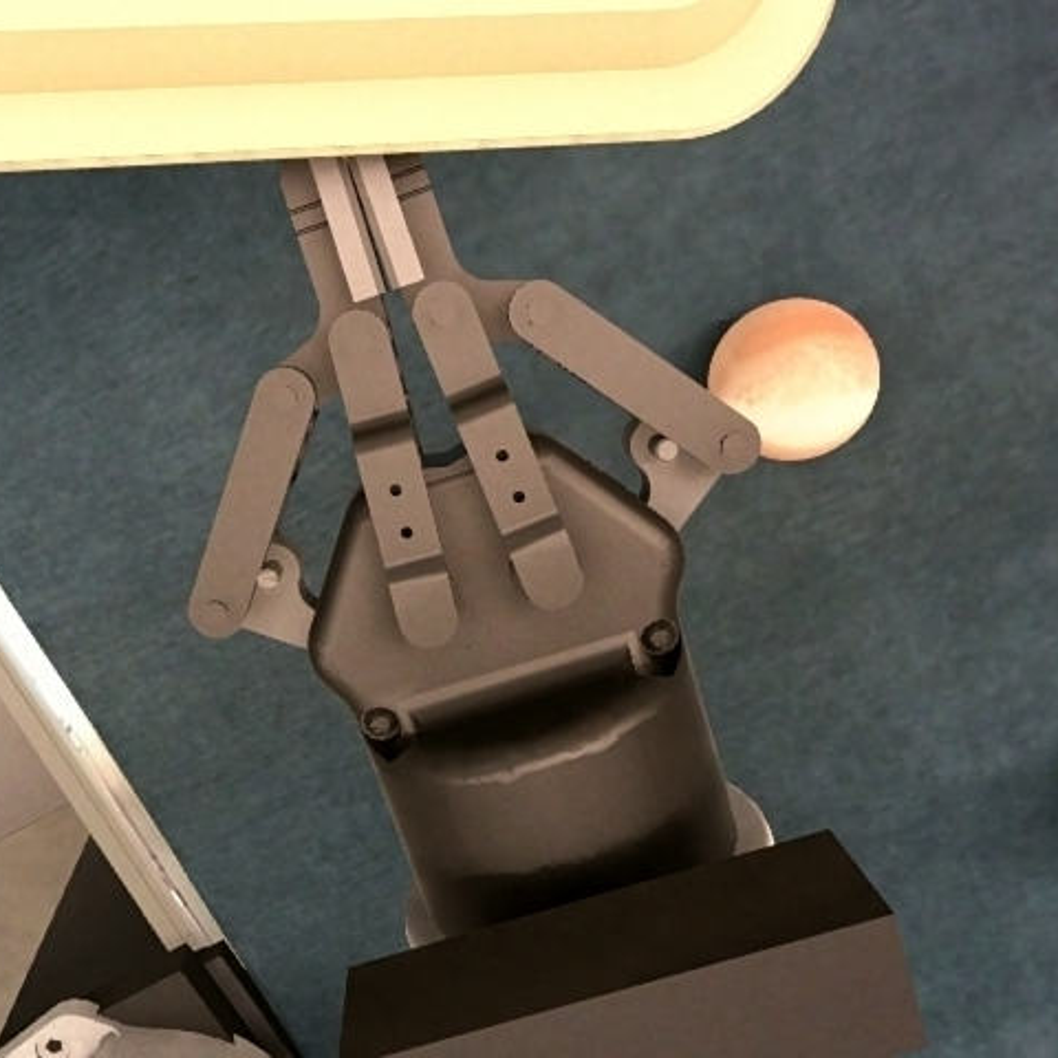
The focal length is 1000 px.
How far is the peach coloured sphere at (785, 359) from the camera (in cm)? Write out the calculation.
Physical size: about 6.2 cm
Opposite edges: (749, 313), (849, 438)
Size in the image = sqrt((849 - 749)^2 + (438 - 313)^2) = 160 px
Distance = focal length * physical size / size in the image = 1000 * 6.2 / 160 = 38.8 cm
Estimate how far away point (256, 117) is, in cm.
17.7
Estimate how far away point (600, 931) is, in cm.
17.0
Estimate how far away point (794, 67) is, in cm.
18.9
